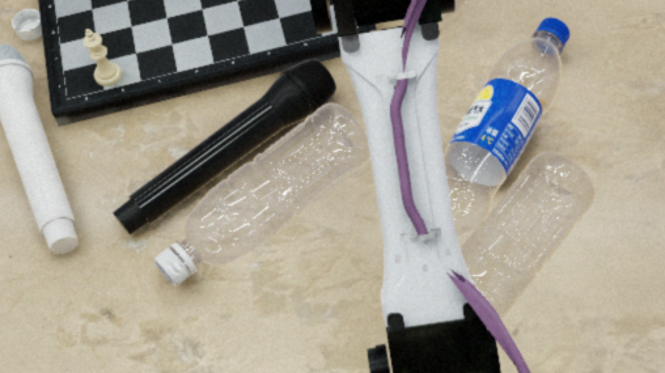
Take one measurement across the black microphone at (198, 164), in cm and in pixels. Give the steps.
Real size: about 23.1 cm
Edge pixels: (119, 223), (327, 70)
Apparent size = sqrt((327 - 119)^2 + (223 - 70)^2) = 258 px
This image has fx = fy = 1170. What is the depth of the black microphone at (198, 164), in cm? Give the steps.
Distance from the camera = focal length * real size / apparent size = 1170 * 23.1 / 258 = 104.8 cm
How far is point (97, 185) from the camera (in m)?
1.078
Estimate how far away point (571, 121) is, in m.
1.070
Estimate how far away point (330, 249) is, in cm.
102.1
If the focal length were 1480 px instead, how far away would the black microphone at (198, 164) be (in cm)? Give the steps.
Distance from the camera = focal length * real size / apparent size = 1480 * 23.1 / 258 = 132.5 cm
